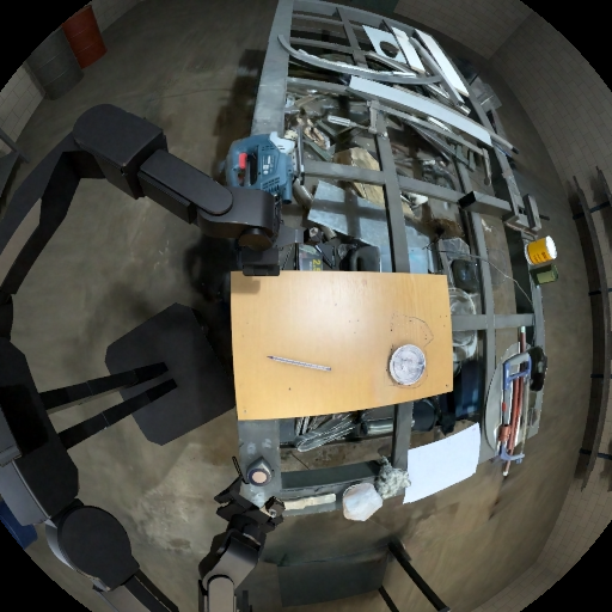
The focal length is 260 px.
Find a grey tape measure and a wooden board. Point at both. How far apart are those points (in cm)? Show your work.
Grey tape measure: pixel (257, 472), depth: about 50.0 cm
Wooden board: pixel (307, 323), depth: about 57.9 cm
Gap across the image: about 36.4 cm
Depth gap = 57.9 - 50.0 = 7.9 cm
Distance = sqrt(gap across the image^2 + depth gap^2) = sqrt(36.4^2 + 7.9^2) = 37.2 cm
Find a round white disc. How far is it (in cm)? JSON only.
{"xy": [401, 360], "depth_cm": 59.2}
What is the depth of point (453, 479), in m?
0.62
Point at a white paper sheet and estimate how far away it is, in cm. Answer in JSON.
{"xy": [430, 463], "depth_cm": 61.1}
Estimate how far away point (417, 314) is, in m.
0.64
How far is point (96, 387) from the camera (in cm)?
52.9
